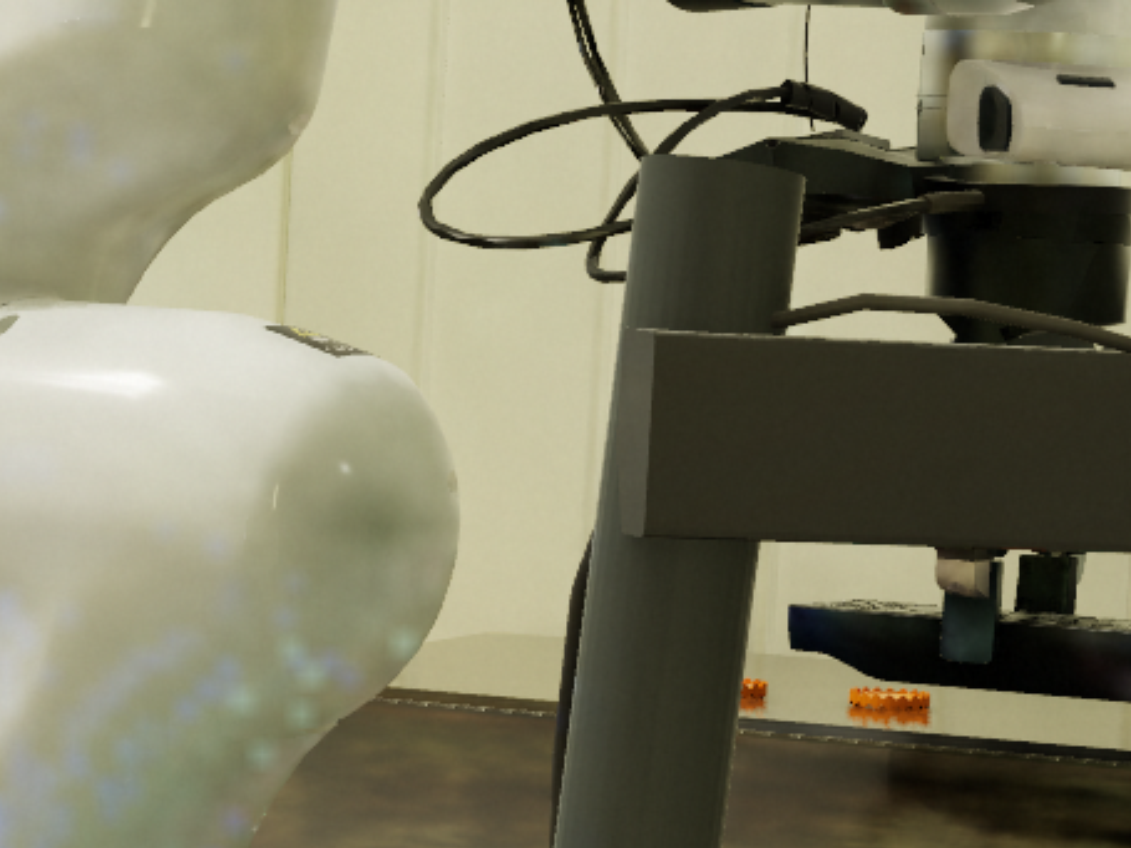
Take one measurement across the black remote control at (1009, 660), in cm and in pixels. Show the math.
True span ~ 2.9 cm
Endpoints: (1007, 690), (1014, 612)
Span in pixels = sqrt((1014 - 1007)**2 + (690 - 612)**2) = 78 px
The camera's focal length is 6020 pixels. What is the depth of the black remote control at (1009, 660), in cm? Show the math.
Distance from the camera = focal length * true span / span in pixels = 6020 * 2.9 / 78 = 223.8 cm
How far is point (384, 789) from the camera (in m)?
2.296
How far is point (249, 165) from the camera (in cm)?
164.2
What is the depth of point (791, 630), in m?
2.214
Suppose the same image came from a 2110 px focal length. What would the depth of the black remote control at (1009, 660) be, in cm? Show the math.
Distance from the camera = focal length * true span / span in pixels = 2110 * 2.9 / 78 = 78.4 cm
